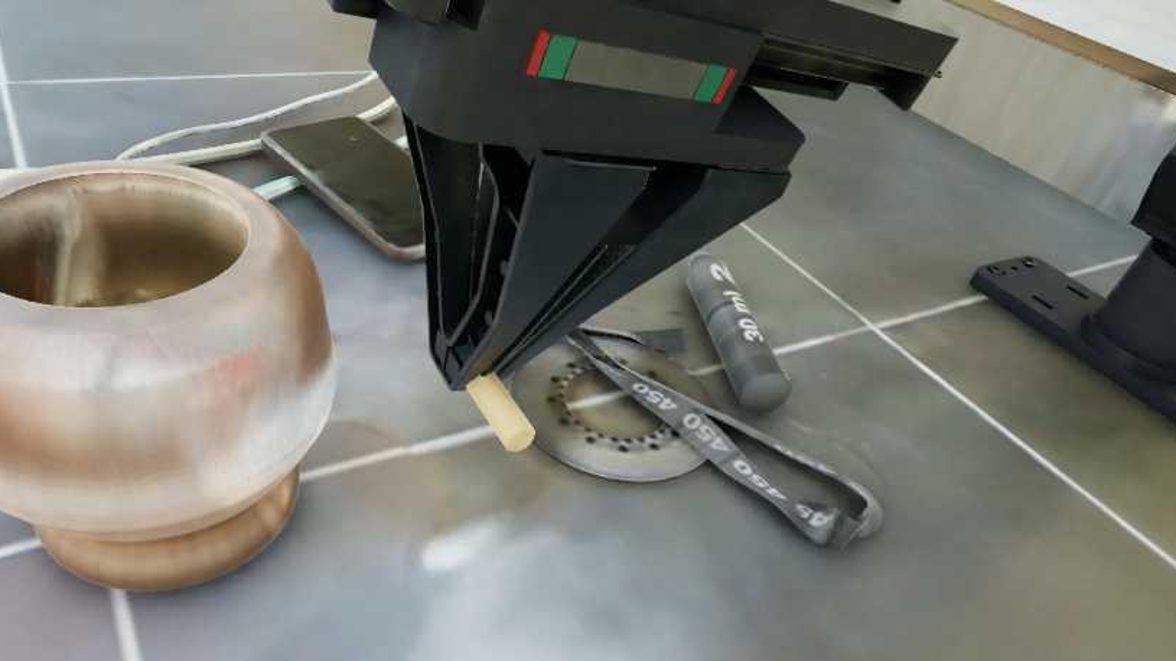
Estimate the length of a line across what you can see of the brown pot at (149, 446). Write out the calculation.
Actual size ≈ 13.6 cm
Edge pixels: (77, 163), (167, 590)
Size in pixels = √((167 - 77)² + (590 - 163)²) = 436 px
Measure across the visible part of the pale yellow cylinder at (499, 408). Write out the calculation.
Actual size ≈ 1.9 cm
Edge pixels: (478, 376), (525, 447)
Size in pixels = √((525 - 478)² + (447 - 376)²) = 85 px
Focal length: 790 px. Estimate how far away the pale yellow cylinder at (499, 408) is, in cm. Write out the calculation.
Depth = focal length × actual size / size in pixels = 790 × 1.9 / 85 = 17.7 cm
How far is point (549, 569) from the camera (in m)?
0.296
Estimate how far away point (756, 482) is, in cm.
34.1
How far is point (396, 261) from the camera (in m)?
0.433
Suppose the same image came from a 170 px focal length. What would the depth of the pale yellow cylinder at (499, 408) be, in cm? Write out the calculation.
Depth = focal length × actual size / size in pixels = 170 × 1.9 / 85 = 3.8 cm
